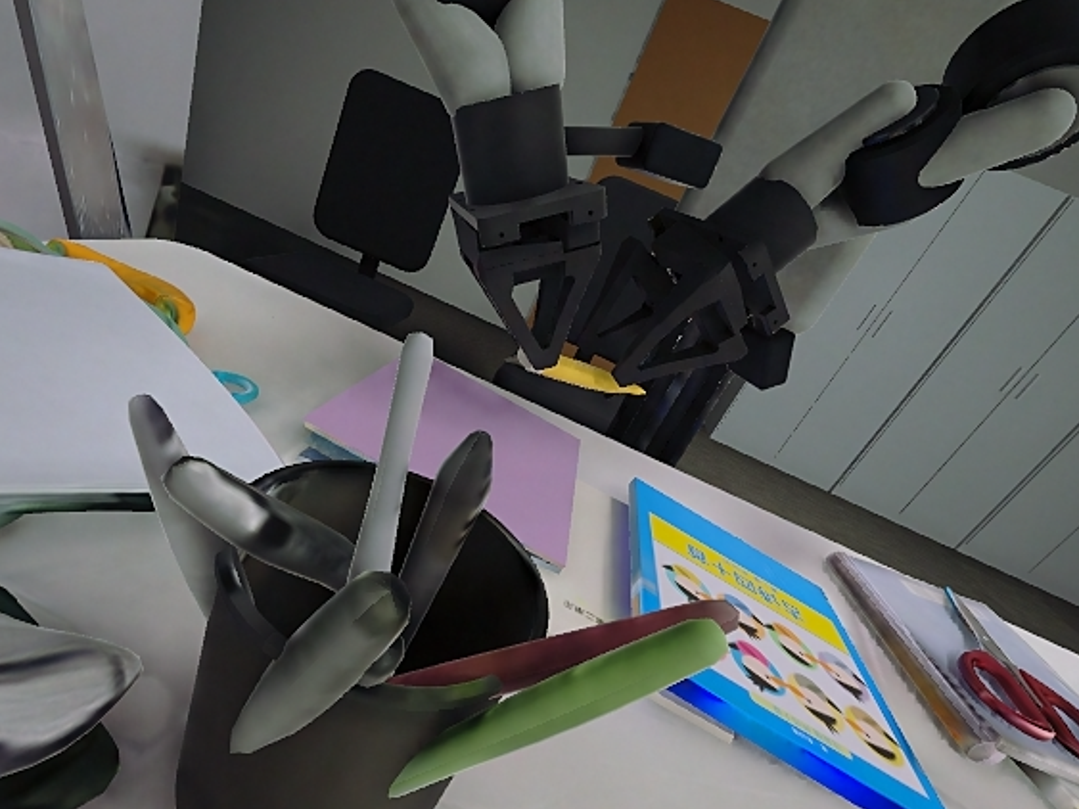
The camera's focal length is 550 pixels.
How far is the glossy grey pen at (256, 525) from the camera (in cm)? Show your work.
Real size: about 1.2 cm
Edge pixels: (243, 550), (272, 496)
Size in pixels = sqrt((272 - 243)^2 + (550 - 496)^2) = 61 px
Distance = focal length * real size / size in pixels = 550 * 1.2 / 61 = 10.8 cm
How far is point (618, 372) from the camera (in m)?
0.346
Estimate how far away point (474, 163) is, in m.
0.278
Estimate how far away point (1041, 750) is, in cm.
31.5
